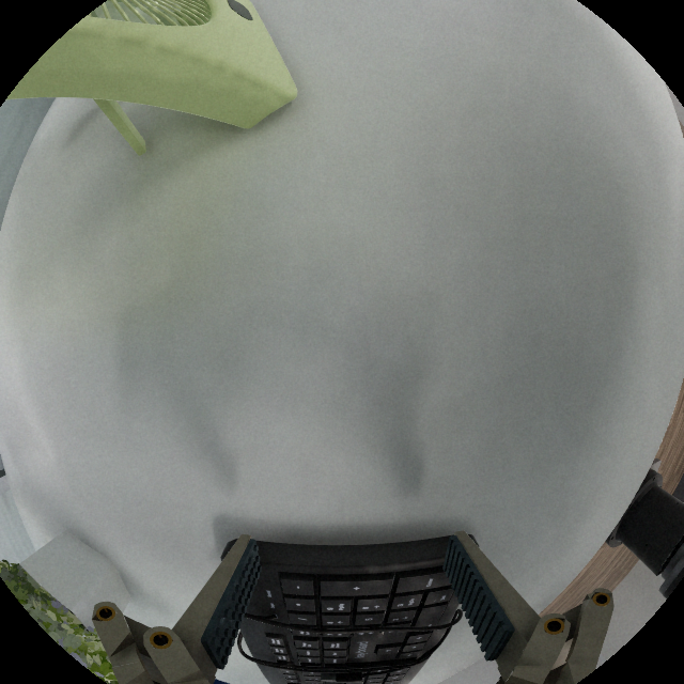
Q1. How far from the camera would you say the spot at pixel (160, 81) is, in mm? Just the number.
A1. 52

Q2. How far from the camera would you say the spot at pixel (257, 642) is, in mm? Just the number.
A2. 117

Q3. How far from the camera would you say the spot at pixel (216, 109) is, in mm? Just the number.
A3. 79

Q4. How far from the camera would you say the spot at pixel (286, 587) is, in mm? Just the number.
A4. 103

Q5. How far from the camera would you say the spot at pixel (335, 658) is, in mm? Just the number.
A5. 117

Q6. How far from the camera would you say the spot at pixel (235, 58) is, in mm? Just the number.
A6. 62

